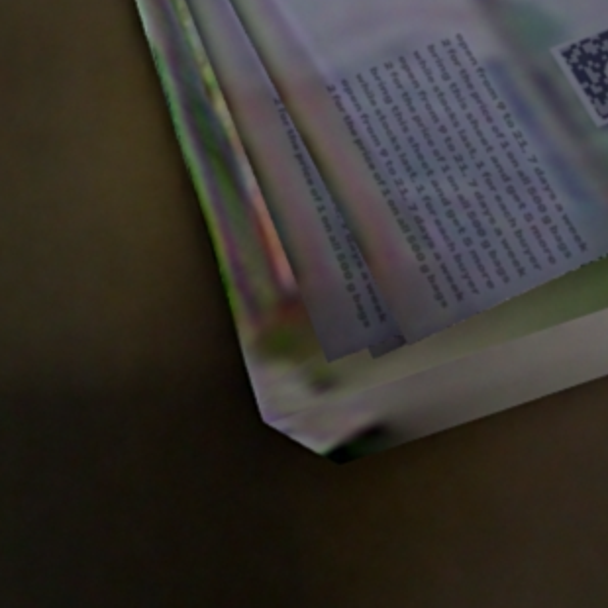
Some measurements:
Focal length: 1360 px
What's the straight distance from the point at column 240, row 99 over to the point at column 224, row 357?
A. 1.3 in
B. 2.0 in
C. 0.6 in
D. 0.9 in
B.

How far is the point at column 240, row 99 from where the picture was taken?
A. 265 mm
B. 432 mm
A.

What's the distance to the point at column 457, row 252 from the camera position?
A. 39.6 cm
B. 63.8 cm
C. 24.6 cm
C.

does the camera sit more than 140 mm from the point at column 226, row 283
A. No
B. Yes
B.

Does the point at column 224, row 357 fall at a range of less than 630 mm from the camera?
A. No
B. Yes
B.

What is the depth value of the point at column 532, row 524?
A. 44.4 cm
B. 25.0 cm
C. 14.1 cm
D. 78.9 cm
B.

